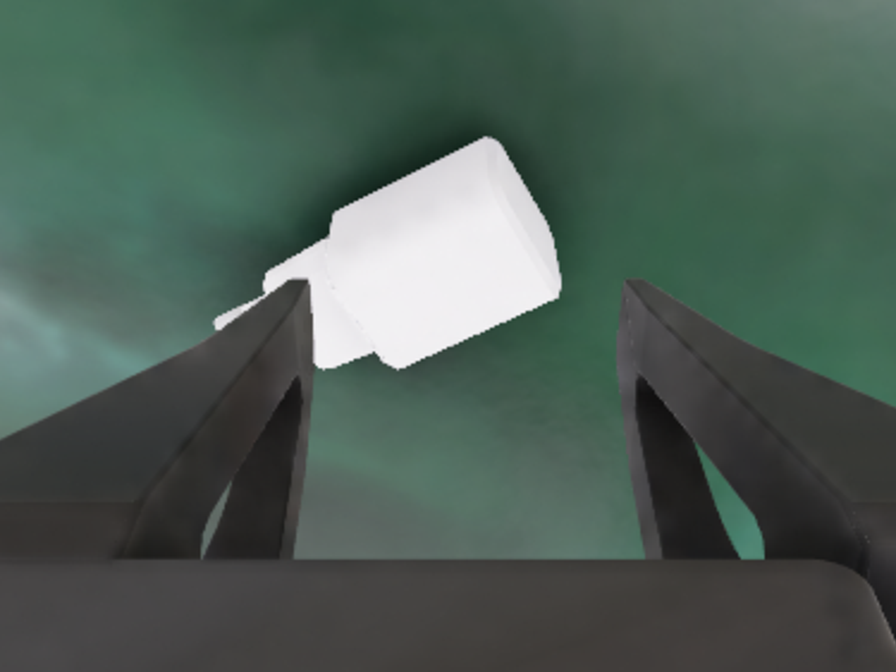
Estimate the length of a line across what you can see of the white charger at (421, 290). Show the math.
Physical size ≈ 4.5 cm
Edges: (373, 191), (448, 346)
Size in pixels = sqrt((448 - 373)^2 + (346 - 191)^2) = 172 px
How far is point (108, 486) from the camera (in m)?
0.078
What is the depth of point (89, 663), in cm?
6.7
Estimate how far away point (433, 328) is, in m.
0.265
